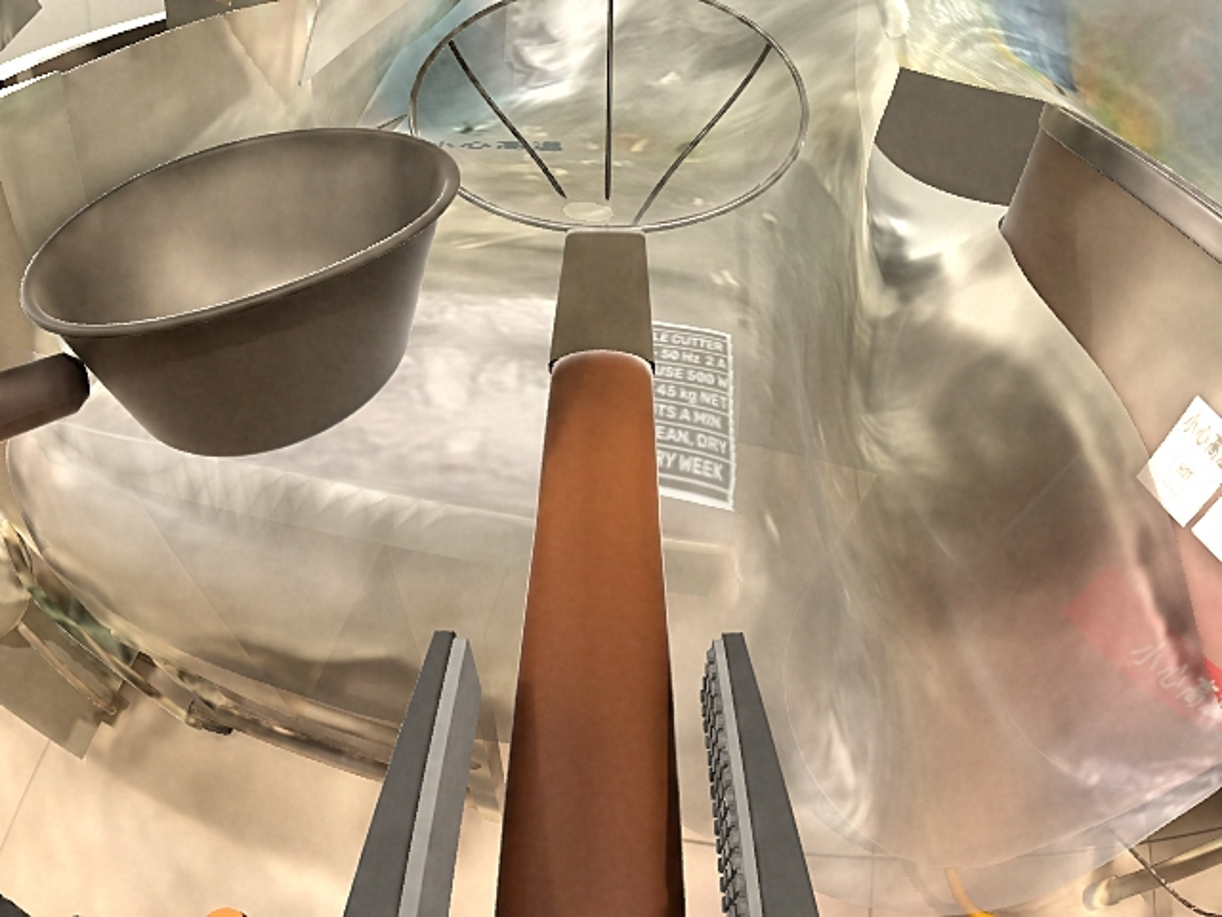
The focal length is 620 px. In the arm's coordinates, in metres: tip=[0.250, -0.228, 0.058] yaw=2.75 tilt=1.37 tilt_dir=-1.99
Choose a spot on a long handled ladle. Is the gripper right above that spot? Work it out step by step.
Long handled ladle: at (186, 295)
Where the gripper would land: (587, 665)
Gap right in the picture: about -0.179 m
Gap up in the picture: about 0.141 m
Picture right, in the arm's axes = (cos(yaw), sin(yaw)) = (cos(2.75), sin(2.75)) = (-0.924, 0.382)
Picture up, in the arm's axes = (-sin(yaw), cos(yaw)) = (-0.382, -0.924)
Move = gap right * picture right + gap up * picture up = -0.179 * (-0.924, 0.382) + 0.141 * (-0.382, -0.924) = (0.112, -0.199) m
Target = tip + move = (0.250, -0.228) + (0.112, -0.199) = (0.362, -0.427) m
Length of the move = sqrt(0.112^2 + (-0.199)^2) = 0.228 m
Lined up (within 0.02 m)? 0.228 >= 0.02, so no
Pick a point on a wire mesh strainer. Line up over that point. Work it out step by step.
Wire mesh strainer: at (648, 123)
Where the gripper would land: (587, 665)
Gap right in the picture: about 0.027 m
Gap up in the picture: about 0.354 m
Picture right, in the arm's axes = (cos(yaw), sin(yaw)) = (cos(2.75), sin(2.75)) = (-0.924, 0.382)
Picture up, in the arm's axes = (-sin(yaw), cos(yaw)) = (-0.382, -0.924)
Move = gap right * picture right + gap up * picture up = 0.027 * (-0.924, 0.382) + 0.354 * (-0.382, -0.924) = (-0.160, -0.317) m
Target = tip + move = (0.250, -0.228) + (-0.160, -0.317) = (0.090, -0.545) m
Length of the move = sqrt((-0.160)^2 + (-0.317)^2) = 0.355 m
Already lined up (within 0.02 m)? 0.355 >= 0.02, so no
